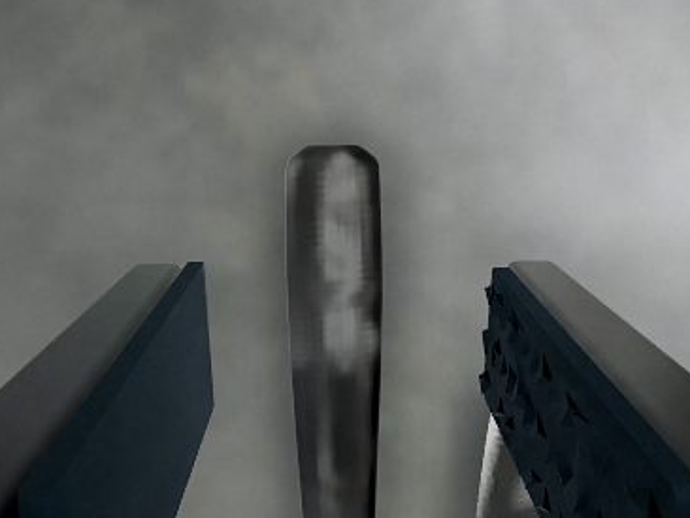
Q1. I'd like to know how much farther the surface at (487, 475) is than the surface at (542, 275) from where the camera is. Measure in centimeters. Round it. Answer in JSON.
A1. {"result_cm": 4}

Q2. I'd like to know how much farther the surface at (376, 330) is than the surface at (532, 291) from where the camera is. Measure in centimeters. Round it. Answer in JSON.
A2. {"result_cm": 4}

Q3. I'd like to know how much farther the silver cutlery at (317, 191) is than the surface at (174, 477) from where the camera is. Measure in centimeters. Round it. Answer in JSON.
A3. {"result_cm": 5}

